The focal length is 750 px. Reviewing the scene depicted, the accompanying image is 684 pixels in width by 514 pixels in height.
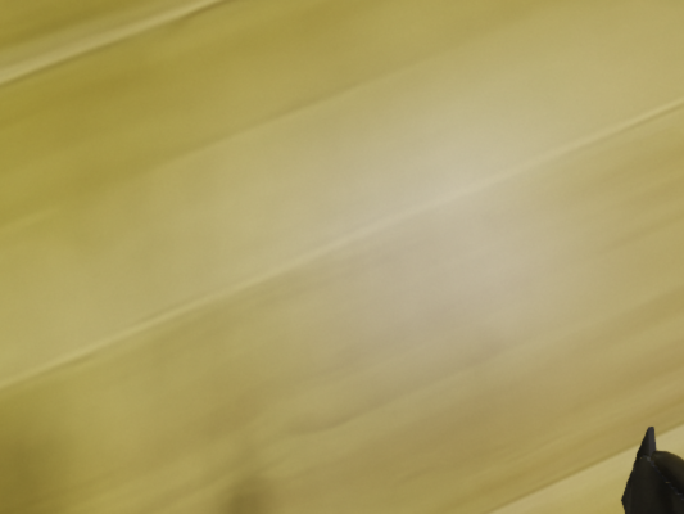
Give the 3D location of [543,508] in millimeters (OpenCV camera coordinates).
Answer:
(92, 115, 344)

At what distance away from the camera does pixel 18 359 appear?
1.092 ft

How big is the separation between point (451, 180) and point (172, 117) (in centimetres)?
13.5

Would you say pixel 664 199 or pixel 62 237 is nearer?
pixel 62 237

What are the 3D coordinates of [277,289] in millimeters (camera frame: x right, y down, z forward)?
(-30, 15, 345)

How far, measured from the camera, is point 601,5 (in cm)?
37.1

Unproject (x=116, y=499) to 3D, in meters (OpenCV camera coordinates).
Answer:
(-0.101, 0.108, 0.330)

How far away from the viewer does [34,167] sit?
0.342 m

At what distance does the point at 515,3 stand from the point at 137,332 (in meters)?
0.240

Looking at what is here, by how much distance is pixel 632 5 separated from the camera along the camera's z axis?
0.372m

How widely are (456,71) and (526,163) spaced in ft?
0.184

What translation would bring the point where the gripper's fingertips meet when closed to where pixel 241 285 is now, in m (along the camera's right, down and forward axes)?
(-0.040, -0.020, 0.243)

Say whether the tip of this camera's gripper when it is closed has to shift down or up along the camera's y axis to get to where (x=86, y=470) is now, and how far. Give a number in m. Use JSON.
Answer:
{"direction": "down", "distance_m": 0.062}

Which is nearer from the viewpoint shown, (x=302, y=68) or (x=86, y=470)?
(x=86, y=470)

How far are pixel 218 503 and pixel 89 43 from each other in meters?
0.221

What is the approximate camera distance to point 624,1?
0.372 metres

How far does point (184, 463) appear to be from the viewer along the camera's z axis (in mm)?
334

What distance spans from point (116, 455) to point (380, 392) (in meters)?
0.123

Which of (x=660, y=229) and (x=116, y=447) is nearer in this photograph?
(x=116, y=447)

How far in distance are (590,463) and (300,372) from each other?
5.53 inches

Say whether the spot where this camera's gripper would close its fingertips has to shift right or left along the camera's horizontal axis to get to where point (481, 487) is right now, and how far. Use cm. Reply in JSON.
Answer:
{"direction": "right", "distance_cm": 7.0}

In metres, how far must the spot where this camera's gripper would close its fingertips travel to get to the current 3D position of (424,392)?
0.250

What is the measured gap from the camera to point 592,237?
35.9cm

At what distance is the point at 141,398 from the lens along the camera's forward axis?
1.100 feet

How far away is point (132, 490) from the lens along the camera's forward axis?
33.1 cm
